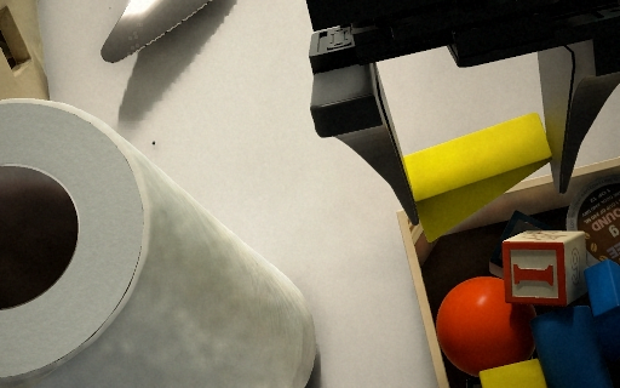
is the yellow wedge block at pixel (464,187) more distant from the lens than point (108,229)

yes

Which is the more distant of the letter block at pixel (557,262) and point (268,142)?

point (268,142)

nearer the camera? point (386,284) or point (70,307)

point (70,307)

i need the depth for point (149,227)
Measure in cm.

approximately 28.9 centimeters

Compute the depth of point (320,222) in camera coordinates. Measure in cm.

approximately 57.1 centimeters

